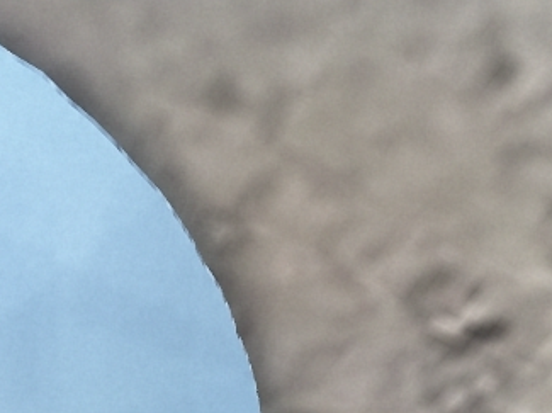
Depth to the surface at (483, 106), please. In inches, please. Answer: The depth is 3.8 in.
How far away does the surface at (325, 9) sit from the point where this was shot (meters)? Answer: Somewhere near 0.091 m.
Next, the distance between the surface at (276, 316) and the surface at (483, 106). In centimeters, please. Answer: Straight line: 3.0 cm.
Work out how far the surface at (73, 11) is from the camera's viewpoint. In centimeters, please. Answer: Maybe 8.9 cm.
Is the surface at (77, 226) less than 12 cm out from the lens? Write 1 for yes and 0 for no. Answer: 1
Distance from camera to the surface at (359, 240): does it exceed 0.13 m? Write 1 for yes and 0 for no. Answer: 0
